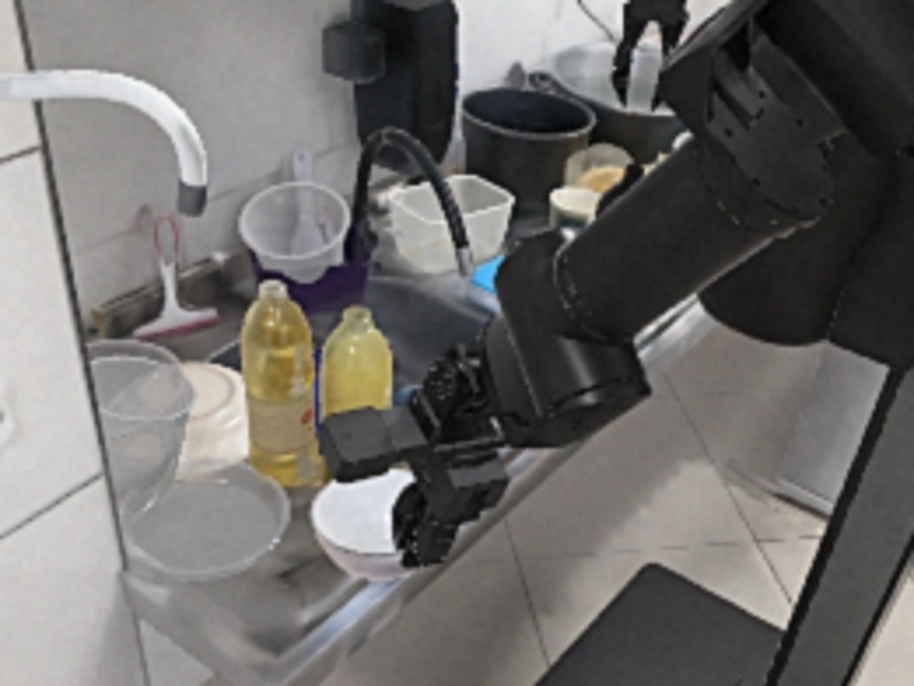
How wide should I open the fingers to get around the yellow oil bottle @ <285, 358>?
2.8 inches
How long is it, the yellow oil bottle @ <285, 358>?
9.1 inches
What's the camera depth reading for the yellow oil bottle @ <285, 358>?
40.9 inches
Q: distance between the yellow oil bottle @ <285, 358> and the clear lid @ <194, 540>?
8.6 inches
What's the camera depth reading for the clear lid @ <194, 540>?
42.6 inches
